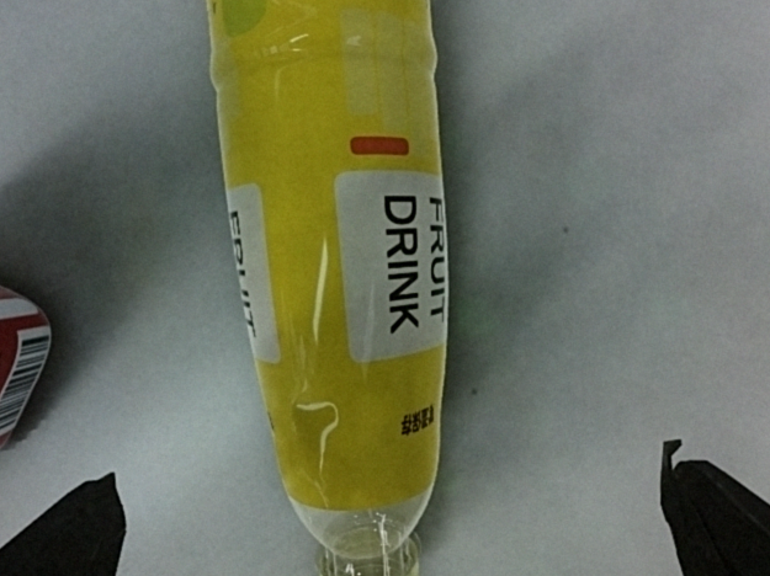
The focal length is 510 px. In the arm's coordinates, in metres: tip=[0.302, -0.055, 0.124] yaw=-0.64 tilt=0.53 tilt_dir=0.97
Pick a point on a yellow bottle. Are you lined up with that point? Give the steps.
Yellow bottle: at (319, 172)
Where the gripper would land: (391, 432)
Gap right in the picture ≈ -0.015 m
Gap up in the picture ≈ 0.066 m
Picture right, in the arm's axes = (cos(yaw), sin(yaw)) = (cos(-0.64), sin(-0.64)) = (0.802, -0.597)
Picture up, in the arm's axes = (-sin(yaw), cos(yaw)) = (0.597, 0.802)
Move = gap right · picture right + gap up · picture up = -0.015 · (0.802, -0.597) + 0.066 · (0.597, 0.802) = (0.027, 0.062) m
New position = tip + move = (0.302, -0.055) + (0.027, 0.062) = (0.329, 0.007) m
Length of the move = √(0.027² + 0.062²) = 0.068 m
Lined up (within 0.02 m)? 0.068 ≥ 0.02, so no
